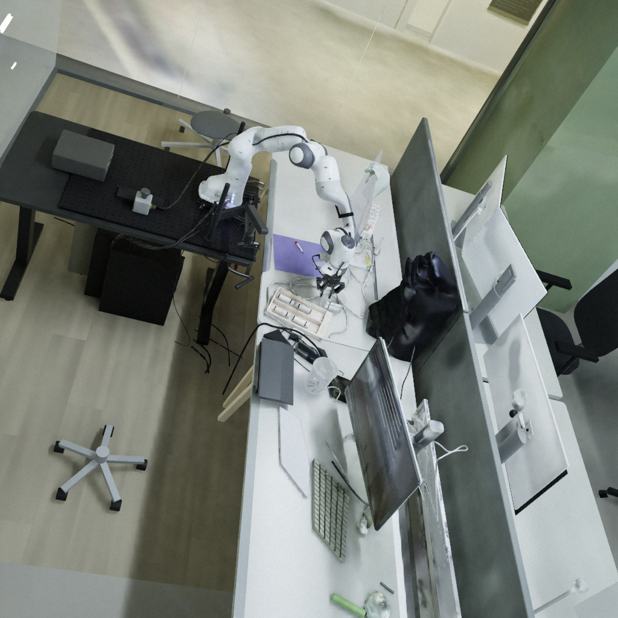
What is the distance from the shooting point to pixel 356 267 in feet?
11.433

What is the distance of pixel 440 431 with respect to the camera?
7.724 feet

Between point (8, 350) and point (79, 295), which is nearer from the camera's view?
point (8, 350)

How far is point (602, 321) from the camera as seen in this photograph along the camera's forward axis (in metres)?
3.956

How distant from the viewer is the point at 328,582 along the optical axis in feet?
7.540

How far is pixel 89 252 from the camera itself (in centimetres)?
362.0

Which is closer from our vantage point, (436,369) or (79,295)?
(436,369)

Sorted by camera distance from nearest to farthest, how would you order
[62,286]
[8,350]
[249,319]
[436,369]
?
[436,369] < [8,350] < [62,286] < [249,319]

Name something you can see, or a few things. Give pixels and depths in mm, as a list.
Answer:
- emergency stop box [140,206]: 3079 mm
- keyboard [331,517]: 2442 mm
- dark grey box [78,160]: 3084 mm
- computer monitor [380,456]: 2397 mm
- black backpack [414,323]: 2984 mm

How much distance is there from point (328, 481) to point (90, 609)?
107.9 cm

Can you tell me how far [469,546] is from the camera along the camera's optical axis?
2.411 metres

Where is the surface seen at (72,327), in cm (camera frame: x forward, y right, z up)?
(348.7, -122.5, -9.5)

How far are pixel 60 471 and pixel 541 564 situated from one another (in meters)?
2.059

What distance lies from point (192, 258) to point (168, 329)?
61.0 centimetres

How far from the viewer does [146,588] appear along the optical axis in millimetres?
2772

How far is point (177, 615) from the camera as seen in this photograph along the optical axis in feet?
9.014

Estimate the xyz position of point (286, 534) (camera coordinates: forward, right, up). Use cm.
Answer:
(236.1, -7.7, -79.1)

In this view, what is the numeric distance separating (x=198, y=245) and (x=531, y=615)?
2.023 m
